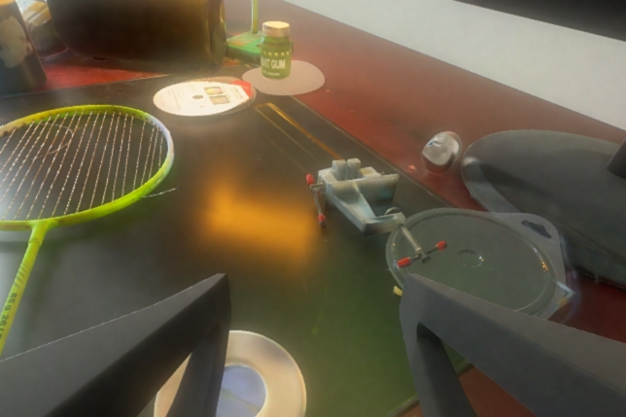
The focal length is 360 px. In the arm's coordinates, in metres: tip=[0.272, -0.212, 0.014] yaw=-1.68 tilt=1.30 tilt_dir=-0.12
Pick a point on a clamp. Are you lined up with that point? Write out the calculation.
Clamp: pixel (367, 185)
Where the gripper would land if lowered vertically: (304, 389)
Offset right in the picture ≈ 0.062 m
Offset up in the picture ≈ 0.207 m
Picture right, in the arm's axes = (cos(yaw), sin(yaw)) = (cos(-1.68), sin(-1.68)) = (-0.109, -0.994)
Picture up, in the arm's axes = (-sin(yaw), cos(yaw)) = (0.994, -0.109)
Move = offset right × picture right + offset up × picture up = 0.062 × (-0.109, -0.994) + 0.207 × (0.994, -0.109) = (0.199, -0.084) m
Target = tip + move = (0.272, -0.212) + (0.199, -0.084) = (0.471, -0.296) m
Length of the move = √(0.199² + (-0.084)²) = 0.216 m
Lined up (within 0.02 m)? 0.216 ≥ 0.02, so no
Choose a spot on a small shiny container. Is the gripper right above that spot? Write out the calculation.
Small shiny container: pixel (440, 153)
Where the gripper would land if lowered vertically: (304, 389)
Offset right in the picture ≈ 0.145 m
Offset up in the picture ≈ 0.267 m
Picture right, in the arm's axes = (cos(yaw), sin(yaw)) = (cos(-1.68), sin(-1.68)) = (-0.109, -0.994)
Picture up, in the arm's axes = (-sin(yaw), cos(yaw)) = (0.994, -0.109)
Move = offset right × picture right + offset up × picture up = 0.145 × (-0.109, -0.994) + 0.267 × (0.994, -0.109) = (0.250, -0.173) m
Target = tip + move = (0.272, -0.212) + (0.250, -0.173) = (0.522, -0.385) m
Length of the move = √(0.250² + (-0.173)²) = 0.304 m
Lined up (within 0.02 m)? 0.304 ≥ 0.02, so no
